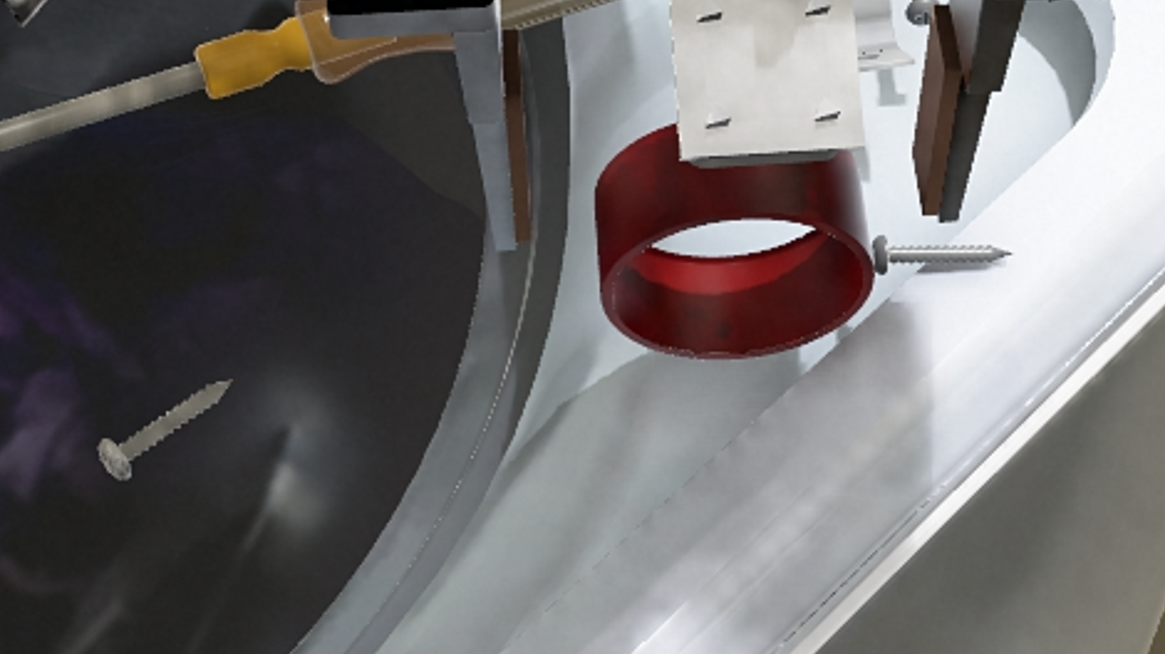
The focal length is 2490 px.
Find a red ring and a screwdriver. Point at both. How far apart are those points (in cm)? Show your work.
Red ring: pixel (794, 315), depth ~ 49.3 cm
Screwdriver: pixel (328, 55), depth ~ 51.9 cm
Offset across the image ~ 10.9 cm
Depth offset = 51.9 - 49.3 = 2.6 cm
Distance = sqrt(offset across the image**2 + depth offset**2) = sqrt(10.9**2 + 2.6**2) = 11.2 cm
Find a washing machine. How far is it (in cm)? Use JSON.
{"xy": [1101, 551], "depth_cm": 63.7}
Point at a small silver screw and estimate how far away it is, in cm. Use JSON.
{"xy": [117, 469], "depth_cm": 46.9}
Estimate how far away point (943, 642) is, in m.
0.561
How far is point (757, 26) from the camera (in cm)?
36.8
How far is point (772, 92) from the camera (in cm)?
36.6
